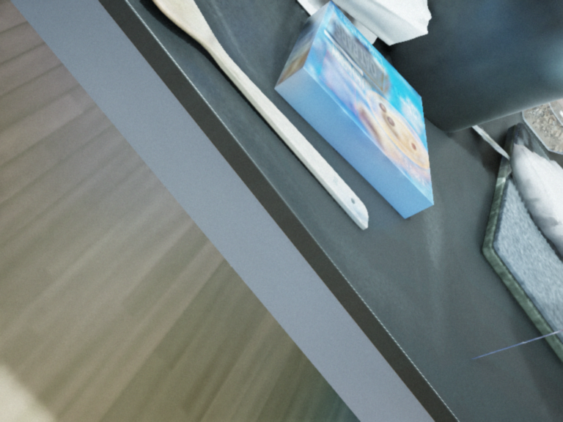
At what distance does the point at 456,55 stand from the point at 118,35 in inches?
15.84

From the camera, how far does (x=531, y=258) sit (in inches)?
33.23

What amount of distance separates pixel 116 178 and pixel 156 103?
922 mm

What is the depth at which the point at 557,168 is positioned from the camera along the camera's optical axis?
1.014m

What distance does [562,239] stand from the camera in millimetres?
897

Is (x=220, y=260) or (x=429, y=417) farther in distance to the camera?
(x=220, y=260)

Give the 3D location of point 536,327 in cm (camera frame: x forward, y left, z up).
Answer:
(82.3, -30.9, -14.1)

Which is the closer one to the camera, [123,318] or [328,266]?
[328,266]

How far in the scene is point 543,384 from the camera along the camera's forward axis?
77.6 centimetres

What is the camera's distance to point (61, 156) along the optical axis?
138.4cm

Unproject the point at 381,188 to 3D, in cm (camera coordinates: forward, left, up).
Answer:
(67.4, -9.9, 2.2)

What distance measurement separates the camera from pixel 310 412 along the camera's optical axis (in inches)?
63.19

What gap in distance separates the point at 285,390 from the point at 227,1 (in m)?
1.131

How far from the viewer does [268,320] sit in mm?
1632

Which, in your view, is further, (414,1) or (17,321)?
(17,321)

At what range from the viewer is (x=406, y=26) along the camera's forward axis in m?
0.734

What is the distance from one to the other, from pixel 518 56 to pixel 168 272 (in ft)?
3.053
